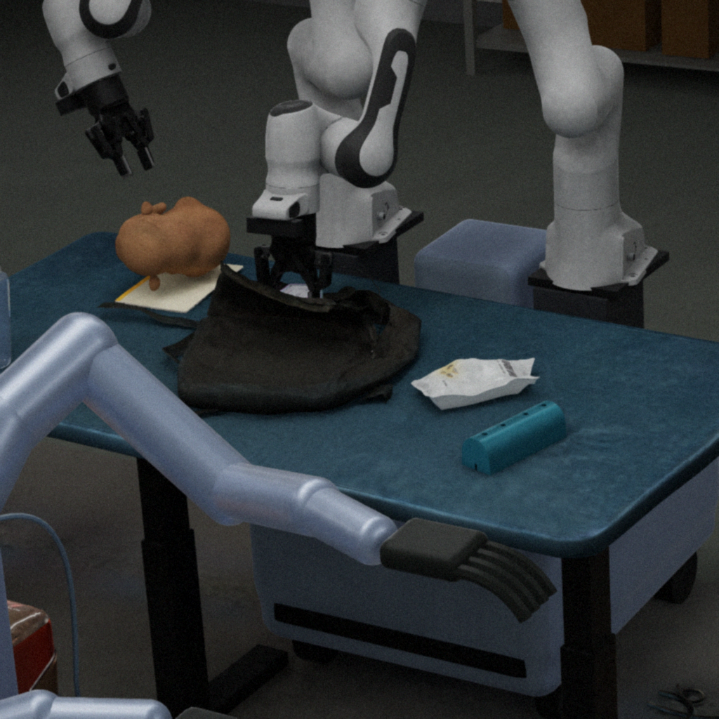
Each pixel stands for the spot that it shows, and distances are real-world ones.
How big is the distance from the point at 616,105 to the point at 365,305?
58.3 centimetres

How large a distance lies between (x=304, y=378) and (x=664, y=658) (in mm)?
1116

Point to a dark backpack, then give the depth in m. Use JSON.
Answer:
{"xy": [264, 325], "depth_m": 4.457}

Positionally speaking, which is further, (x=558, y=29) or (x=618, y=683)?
(x=618, y=683)

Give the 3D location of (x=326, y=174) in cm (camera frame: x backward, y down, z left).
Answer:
(-484.1, -32.9, 5.9)

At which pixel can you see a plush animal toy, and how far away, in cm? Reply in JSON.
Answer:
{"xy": [193, 253], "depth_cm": 468.5}

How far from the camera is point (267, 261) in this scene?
4.507 meters

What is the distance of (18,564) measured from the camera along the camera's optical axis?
5.539 meters

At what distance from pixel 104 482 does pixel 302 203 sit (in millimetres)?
1621

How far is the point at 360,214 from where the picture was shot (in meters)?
4.867

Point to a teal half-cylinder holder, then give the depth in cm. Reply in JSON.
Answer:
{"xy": [522, 426], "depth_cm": 404.9}

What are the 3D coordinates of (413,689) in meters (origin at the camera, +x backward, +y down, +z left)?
(-4.985, 0.604, -0.098)

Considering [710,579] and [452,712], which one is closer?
[452,712]

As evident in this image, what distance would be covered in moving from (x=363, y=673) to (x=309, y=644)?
4.57 inches

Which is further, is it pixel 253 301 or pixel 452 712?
pixel 452 712

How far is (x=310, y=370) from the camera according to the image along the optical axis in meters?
4.320

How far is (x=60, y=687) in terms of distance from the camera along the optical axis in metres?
5.067

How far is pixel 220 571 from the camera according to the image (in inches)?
214.74

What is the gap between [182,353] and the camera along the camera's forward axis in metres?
4.489

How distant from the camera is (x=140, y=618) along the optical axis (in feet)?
17.378
